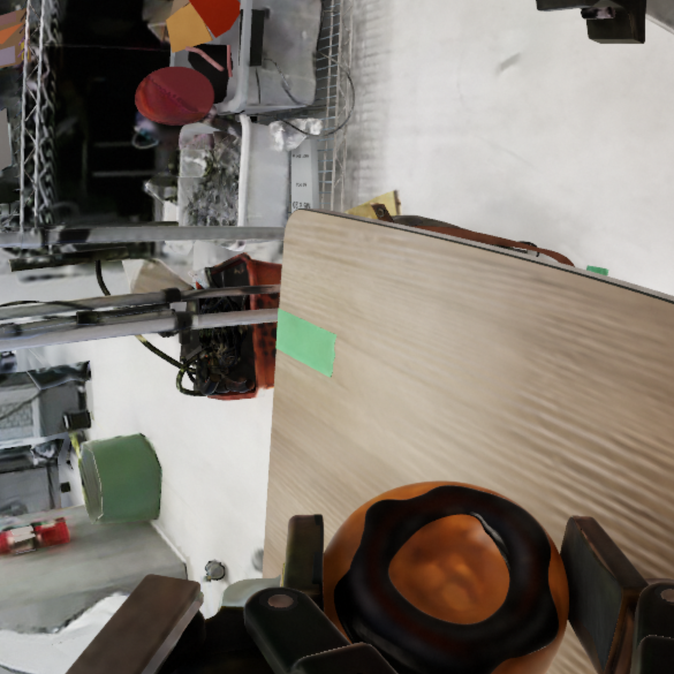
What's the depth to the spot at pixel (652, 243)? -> 95.5 cm
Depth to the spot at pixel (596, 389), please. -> 22.5 cm
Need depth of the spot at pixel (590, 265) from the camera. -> 105.3 cm
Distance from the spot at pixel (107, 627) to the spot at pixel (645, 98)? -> 104.9 cm
